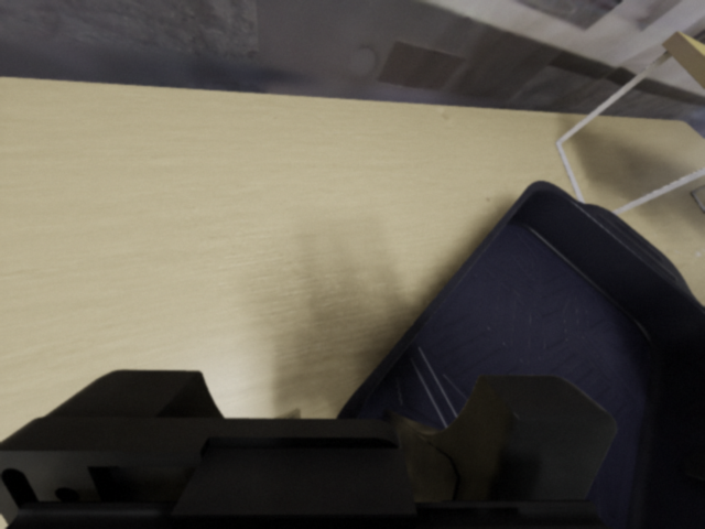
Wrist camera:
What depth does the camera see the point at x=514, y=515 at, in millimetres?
32

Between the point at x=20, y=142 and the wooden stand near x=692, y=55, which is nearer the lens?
point at x=20, y=142

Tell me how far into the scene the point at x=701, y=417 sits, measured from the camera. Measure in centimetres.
21.7

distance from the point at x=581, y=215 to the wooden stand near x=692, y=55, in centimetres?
24.5

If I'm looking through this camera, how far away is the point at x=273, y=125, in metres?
0.288

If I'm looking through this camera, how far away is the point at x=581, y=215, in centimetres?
27.7

